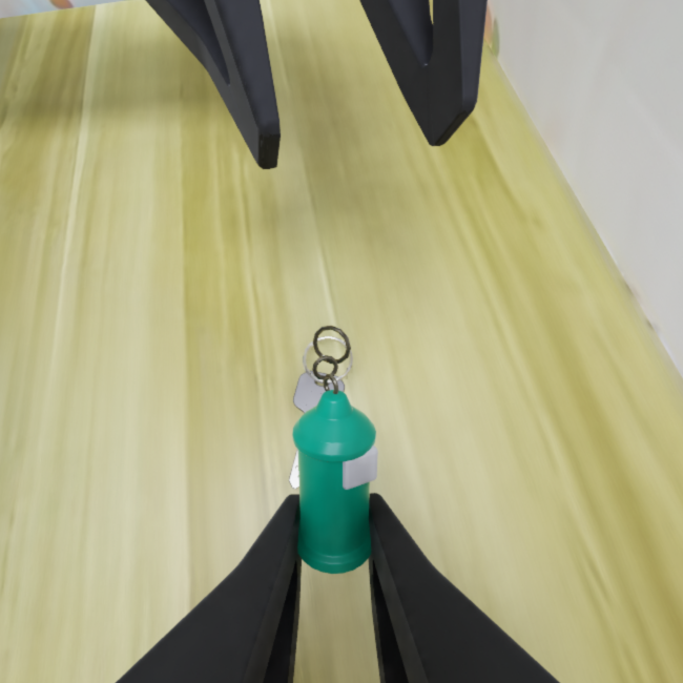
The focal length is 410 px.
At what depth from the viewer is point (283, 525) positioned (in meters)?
0.085

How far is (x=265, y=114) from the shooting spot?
6.6cm

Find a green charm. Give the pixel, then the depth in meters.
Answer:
(342, 456), 0.081 meters

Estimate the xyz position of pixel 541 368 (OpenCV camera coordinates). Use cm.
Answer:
(11.0, 1.5, 23.3)

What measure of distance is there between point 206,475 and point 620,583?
7.79 inches

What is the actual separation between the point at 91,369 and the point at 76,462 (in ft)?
0.172

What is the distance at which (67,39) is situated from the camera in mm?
365

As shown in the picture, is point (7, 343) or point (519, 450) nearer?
point (519, 450)

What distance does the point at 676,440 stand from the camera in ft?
0.711

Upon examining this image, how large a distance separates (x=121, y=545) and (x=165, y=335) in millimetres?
112

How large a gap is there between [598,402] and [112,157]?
0.363 meters

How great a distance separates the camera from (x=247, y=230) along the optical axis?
27.3 cm

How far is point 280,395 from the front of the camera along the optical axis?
0.743ft

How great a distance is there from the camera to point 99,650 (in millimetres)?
179

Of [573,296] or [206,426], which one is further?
[573,296]

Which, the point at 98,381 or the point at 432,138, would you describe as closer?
the point at 432,138

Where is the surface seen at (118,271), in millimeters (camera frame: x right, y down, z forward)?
(-145, -45, 260)

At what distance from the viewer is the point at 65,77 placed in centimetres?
34.2
